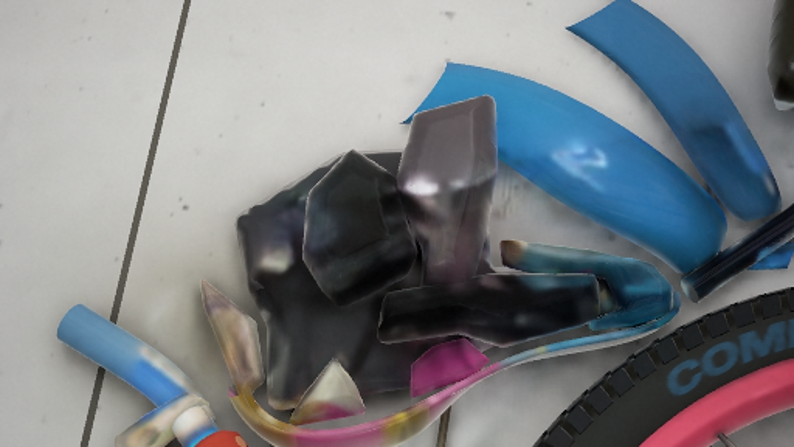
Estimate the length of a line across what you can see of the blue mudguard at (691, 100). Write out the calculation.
True span: about 4.1 cm
Endpoints: (667, 123), (716, 79)
Span in pixels = sqrt((716 - 667)^2 + (123 - 79)^2) = 66 px
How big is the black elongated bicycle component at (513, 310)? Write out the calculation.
True span: about 12.1 cm
Endpoints: (381, 310), (600, 310)
Span in pixels = 600 - 381 = 219 px
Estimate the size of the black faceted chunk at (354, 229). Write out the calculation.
True span: about 7.4 cm
Endpoints: (326, 174), (384, 288)
Span in pixels = sqrt((384 - 326)^2 + (288 - 174)^2) = 128 px
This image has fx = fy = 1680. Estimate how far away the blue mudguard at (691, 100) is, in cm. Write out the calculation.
Distance from the camera = focal length * true span / span in pixels = 1680 * 4.1 / 66 = 104.4 cm
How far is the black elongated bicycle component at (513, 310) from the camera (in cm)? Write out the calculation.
Distance from the camera = focal length * true span / span in pixels = 1680 * 12.1 / 219 = 92.8 cm
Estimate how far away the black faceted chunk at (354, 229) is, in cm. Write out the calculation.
Distance from the camera = focal length * true span / span in pixels = 1680 * 7.4 / 128 = 97.1 cm
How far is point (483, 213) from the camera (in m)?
0.942
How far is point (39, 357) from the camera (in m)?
0.987
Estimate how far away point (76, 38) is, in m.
1.086
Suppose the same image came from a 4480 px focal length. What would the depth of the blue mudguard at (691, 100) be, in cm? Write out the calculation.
Distance from the camera = focal length * true span / span in pixels = 4480 * 4.1 / 66 = 278.3 cm
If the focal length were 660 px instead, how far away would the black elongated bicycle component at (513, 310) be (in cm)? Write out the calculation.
Distance from the camera = focal length * true span / span in pixels = 660 * 12.1 / 219 = 36.5 cm
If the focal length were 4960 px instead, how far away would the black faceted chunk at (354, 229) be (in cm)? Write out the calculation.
Distance from the camera = focal length * true span / span in pixels = 4960 * 7.4 / 128 = 286.8 cm
